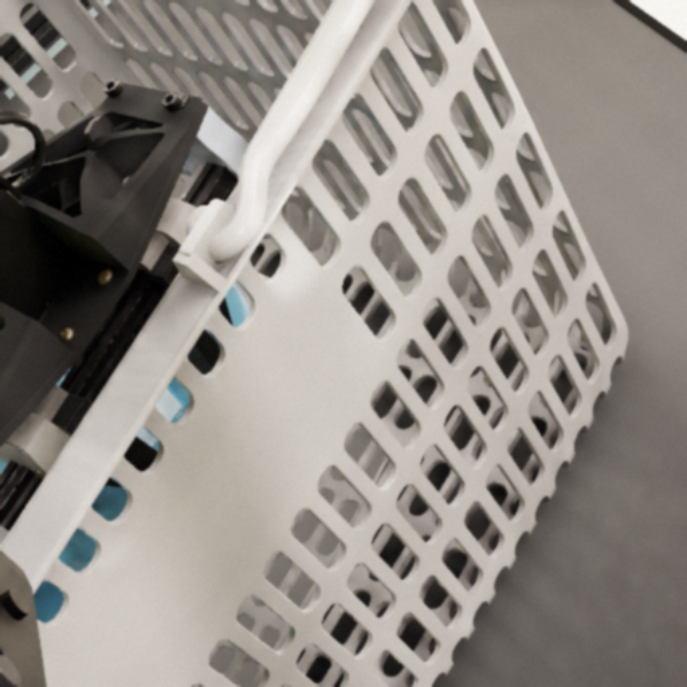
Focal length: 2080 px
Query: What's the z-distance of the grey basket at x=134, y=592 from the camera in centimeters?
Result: 59.2 centimeters.
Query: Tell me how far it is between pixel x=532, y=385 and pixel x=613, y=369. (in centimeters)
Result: About 8.3 centimeters apart.
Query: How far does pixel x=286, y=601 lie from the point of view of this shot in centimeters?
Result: I'd say 64.6 centimeters.
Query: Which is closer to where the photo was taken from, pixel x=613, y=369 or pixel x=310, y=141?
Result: Pixel x=310, y=141.
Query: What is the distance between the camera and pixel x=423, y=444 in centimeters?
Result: 67.5 centimeters from the camera.
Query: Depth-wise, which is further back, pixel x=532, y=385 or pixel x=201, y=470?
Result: It's pixel x=532, y=385.
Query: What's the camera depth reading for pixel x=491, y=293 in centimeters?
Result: Depth: 67.9 centimeters.
